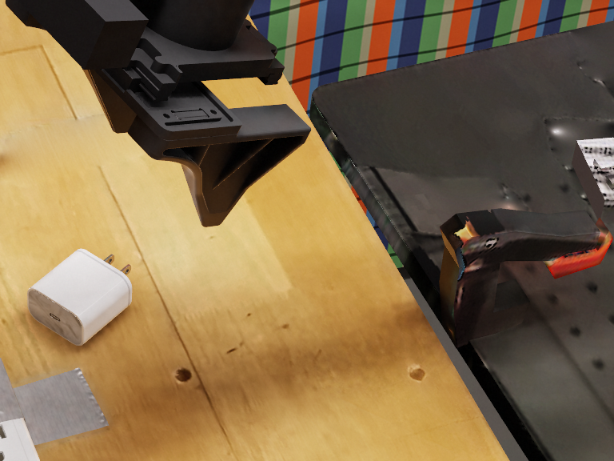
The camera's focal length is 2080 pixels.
* **range to the white charger at <95, 289>:** 117.6 centimeters.
* **the spot at pixel <243, 399> z-depth:** 116.2 centimeters.
* **farther one between the spot at pixel <64, 2> and the spot at pixel <447, 436>:** The spot at pixel <447, 436>.
* **the spot at pixel <55, 222> distance from viewpoint:** 125.1 centimeters.
* **distance camera to the spot at pixel <52, 323>:** 118.2 centimeters.
* **the spot at pixel <317, 357> distance from viewpoint:** 118.9 centimeters.
* **the spot at pixel <117, 418> z-depth:** 114.4 centimeters.
